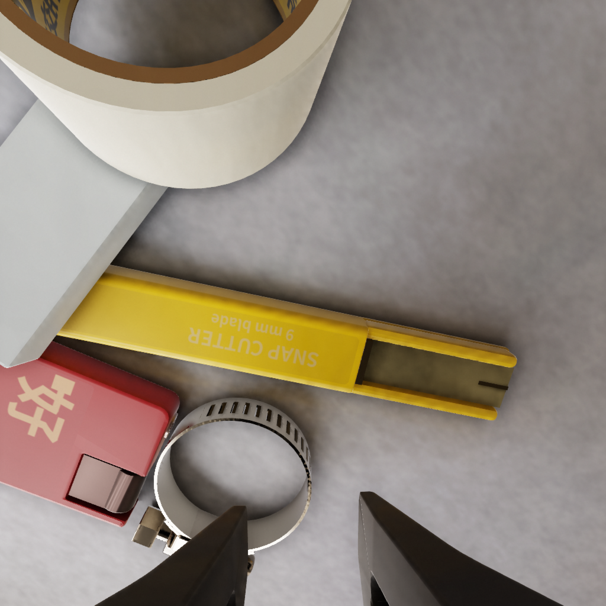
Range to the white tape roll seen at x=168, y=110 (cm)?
4.5 cm or so.
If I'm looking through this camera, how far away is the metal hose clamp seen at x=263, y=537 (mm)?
It's 99 mm away.
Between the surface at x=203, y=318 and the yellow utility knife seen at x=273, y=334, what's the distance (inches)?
roughly 0.6 in
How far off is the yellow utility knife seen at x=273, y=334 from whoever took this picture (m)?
Roughly 0.085 m from the viewpoint.
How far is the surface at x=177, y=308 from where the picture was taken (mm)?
The surface at x=177, y=308 sits about 84 mm away.
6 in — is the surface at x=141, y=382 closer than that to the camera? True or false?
True.
